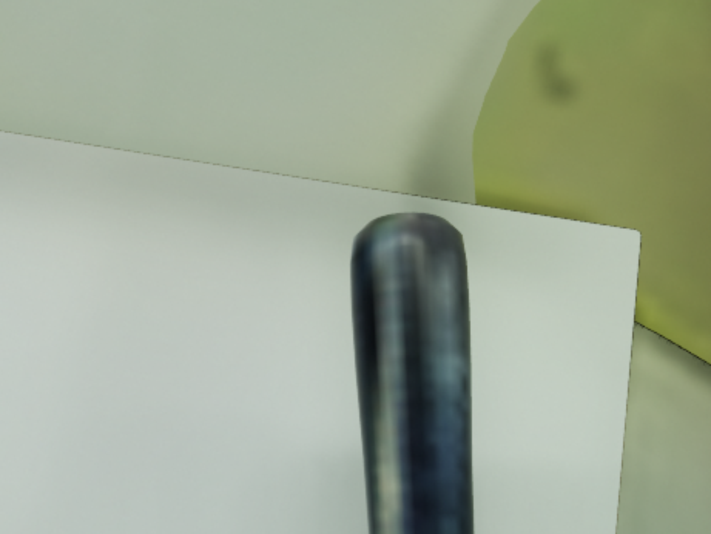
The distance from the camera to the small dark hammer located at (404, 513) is 9.5cm.
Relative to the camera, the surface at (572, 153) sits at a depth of 16.8cm.
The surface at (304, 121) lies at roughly 17.4cm from the camera.
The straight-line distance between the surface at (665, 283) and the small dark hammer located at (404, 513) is 8.8cm.
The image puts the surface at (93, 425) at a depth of 15.9cm.
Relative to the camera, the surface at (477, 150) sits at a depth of 17.0cm.
